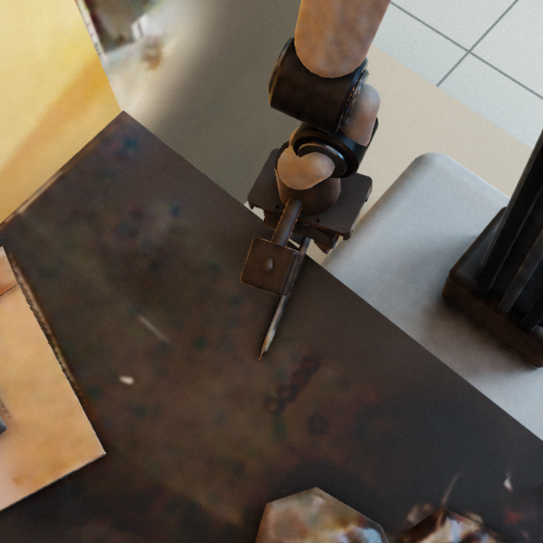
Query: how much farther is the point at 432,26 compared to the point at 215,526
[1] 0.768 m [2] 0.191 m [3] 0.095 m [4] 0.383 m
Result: [1]
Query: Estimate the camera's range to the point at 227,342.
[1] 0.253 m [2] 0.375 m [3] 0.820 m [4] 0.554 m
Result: [3]
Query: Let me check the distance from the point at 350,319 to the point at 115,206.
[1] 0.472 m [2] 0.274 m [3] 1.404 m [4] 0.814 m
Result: [2]
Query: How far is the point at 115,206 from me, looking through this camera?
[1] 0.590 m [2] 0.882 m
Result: [2]
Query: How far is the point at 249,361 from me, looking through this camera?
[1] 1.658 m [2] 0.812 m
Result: [2]
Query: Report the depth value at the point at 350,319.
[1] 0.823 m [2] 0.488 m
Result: [1]
